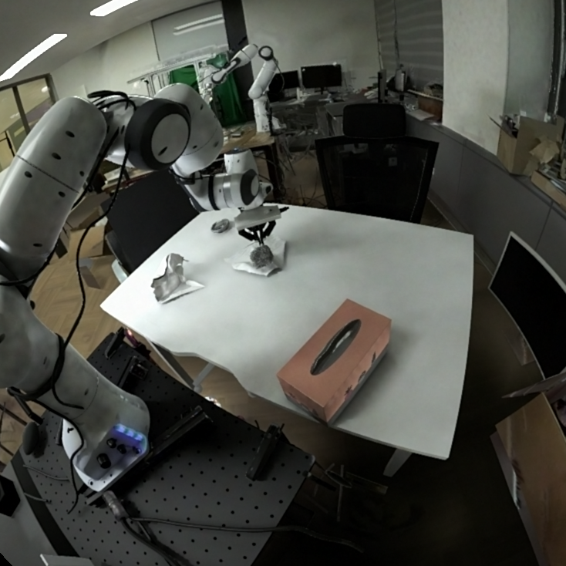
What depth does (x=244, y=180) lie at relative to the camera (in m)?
0.692

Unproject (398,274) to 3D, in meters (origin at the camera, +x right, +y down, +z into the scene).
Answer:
(0.346, -0.023, 0.830)

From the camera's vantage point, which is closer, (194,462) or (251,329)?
(194,462)

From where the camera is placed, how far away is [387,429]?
20.39 inches

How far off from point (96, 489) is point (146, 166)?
1.835 ft

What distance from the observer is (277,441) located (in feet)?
1.521

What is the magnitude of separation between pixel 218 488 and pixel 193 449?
9.2 cm

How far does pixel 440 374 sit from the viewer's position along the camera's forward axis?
0.574 metres

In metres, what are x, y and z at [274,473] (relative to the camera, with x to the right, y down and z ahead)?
(-0.024, 0.321, 0.421)

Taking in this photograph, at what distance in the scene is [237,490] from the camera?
1.336 feet

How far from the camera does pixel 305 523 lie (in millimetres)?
890

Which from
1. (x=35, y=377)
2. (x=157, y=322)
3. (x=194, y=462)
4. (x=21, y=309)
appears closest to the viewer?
(x=21, y=309)

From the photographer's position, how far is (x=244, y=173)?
70.1 centimetres

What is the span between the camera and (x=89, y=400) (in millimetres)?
368

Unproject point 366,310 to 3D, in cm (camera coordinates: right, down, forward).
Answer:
(17.8, 5.9, 60.5)

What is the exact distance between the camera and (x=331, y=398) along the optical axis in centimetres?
47.8

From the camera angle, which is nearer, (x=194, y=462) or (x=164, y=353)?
(x=194, y=462)

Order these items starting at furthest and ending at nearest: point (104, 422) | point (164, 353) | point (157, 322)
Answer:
point (164, 353) > point (157, 322) > point (104, 422)

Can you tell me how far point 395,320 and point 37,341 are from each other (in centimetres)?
74.3

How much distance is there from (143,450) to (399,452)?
26.12 inches

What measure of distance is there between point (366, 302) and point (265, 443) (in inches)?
18.99

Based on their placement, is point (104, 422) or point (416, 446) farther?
point (416, 446)

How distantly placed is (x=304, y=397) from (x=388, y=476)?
86.7 cm
